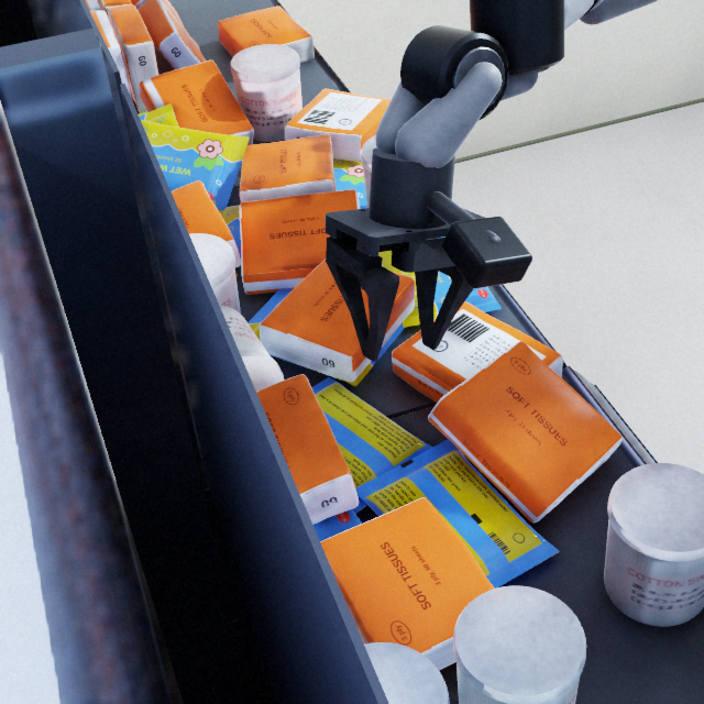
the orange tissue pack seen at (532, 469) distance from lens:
787 millimetres
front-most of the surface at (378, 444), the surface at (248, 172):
the surface at (378, 444)
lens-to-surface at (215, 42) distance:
1427 millimetres
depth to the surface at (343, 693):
403 millimetres
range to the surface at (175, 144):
1133 millimetres
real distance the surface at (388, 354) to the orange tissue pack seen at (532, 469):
206 millimetres
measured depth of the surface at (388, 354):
951 millimetres
